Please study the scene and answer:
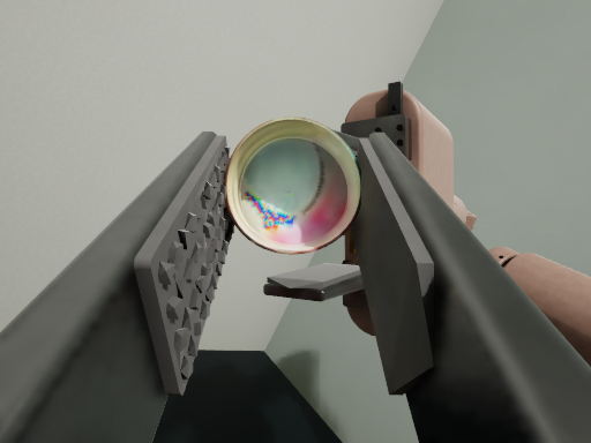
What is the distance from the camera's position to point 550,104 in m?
0.620

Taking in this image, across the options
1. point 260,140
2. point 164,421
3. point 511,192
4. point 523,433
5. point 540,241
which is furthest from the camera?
point 511,192

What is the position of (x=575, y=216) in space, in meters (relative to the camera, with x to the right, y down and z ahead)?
(0.425, -0.008, 0.558)

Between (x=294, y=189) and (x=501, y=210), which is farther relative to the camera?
(x=501, y=210)

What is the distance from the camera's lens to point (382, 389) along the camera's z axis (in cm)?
68.5

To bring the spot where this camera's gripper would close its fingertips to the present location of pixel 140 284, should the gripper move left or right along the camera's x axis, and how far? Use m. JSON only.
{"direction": "left", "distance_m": 0.018}

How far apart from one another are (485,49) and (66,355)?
869 millimetres

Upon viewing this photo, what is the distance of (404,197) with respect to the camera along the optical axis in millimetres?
56

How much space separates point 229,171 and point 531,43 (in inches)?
31.42

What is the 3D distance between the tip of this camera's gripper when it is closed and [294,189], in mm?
5

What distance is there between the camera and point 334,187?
0.096 m

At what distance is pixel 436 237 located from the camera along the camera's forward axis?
45 mm

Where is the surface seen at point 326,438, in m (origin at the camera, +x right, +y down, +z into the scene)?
(0.053, 0.380, 0.640)

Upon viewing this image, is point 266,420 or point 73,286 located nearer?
point 73,286

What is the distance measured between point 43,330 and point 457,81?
846 mm

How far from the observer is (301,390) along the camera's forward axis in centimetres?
80.2

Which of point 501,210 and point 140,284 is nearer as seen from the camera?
point 140,284

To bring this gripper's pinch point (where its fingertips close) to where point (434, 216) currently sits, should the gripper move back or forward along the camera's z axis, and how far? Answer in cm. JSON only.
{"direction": "back", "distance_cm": 4.1}

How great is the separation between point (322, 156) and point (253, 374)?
2.332ft

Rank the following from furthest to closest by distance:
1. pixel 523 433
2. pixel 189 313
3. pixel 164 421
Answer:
1. pixel 164 421
2. pixel 189 313
3. pixel 523 433

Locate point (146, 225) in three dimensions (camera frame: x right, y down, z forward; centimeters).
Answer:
(-1.9, 0.1, 4.7)

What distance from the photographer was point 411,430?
63.4cm

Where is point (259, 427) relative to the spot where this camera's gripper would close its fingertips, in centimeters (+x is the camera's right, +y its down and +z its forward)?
(-5.7, 33.9, 49.6)

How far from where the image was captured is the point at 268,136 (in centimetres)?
8.9

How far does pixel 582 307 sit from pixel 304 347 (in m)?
0.628

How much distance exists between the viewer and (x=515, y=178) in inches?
24.67

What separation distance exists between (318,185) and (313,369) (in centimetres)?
77.5
